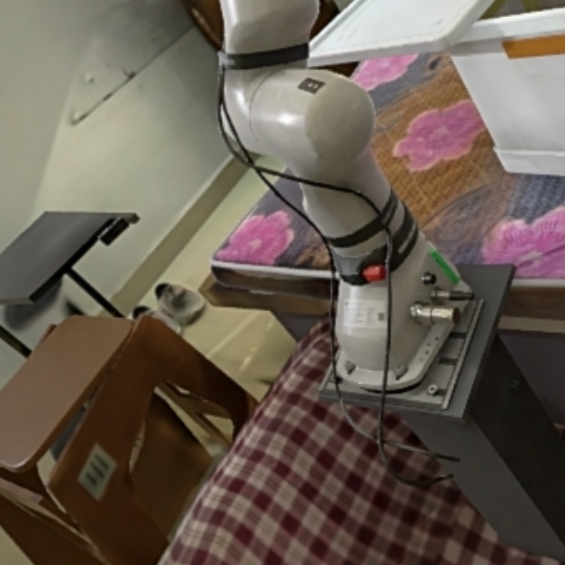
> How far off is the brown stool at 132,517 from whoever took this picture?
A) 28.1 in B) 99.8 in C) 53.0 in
C
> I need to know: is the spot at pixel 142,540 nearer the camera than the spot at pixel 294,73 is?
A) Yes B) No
B
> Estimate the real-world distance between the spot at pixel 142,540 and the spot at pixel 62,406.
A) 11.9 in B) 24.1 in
A
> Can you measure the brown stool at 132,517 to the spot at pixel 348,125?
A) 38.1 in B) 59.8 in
A
